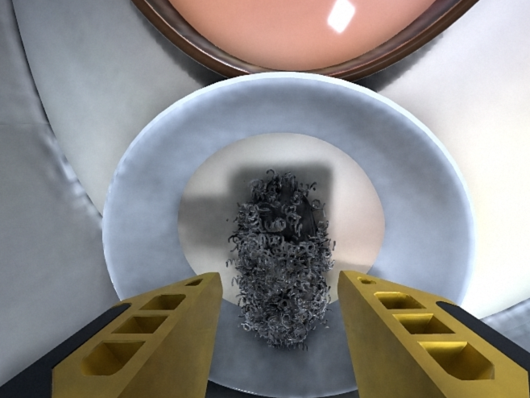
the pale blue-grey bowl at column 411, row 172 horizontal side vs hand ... right
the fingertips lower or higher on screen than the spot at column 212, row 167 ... lower
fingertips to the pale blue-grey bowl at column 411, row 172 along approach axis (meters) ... 0.007
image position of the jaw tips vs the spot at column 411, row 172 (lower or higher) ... lower
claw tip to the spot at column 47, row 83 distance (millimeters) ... 123
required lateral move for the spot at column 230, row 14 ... left
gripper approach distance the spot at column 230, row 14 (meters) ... 0.027
